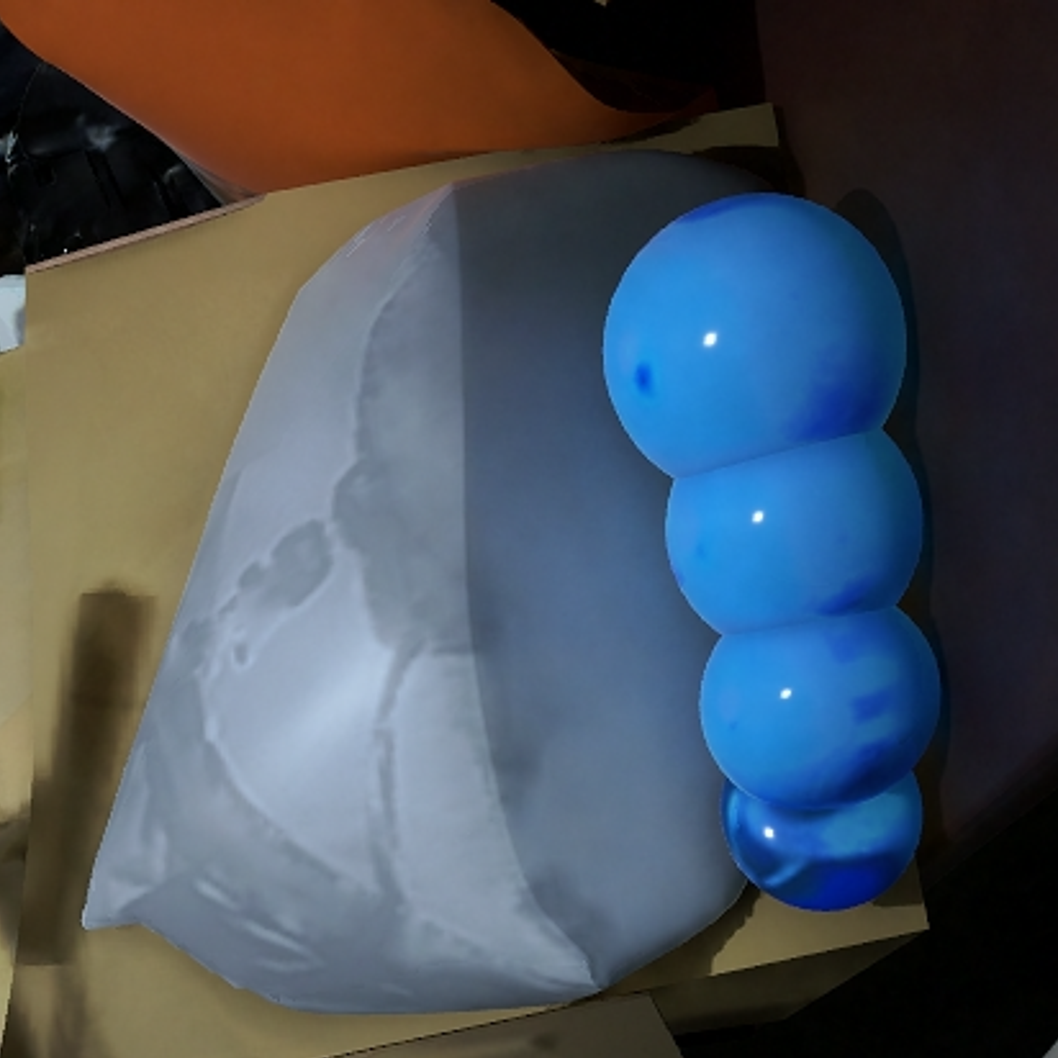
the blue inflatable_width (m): 0.127
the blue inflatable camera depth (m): 1.138
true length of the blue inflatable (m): 0.363
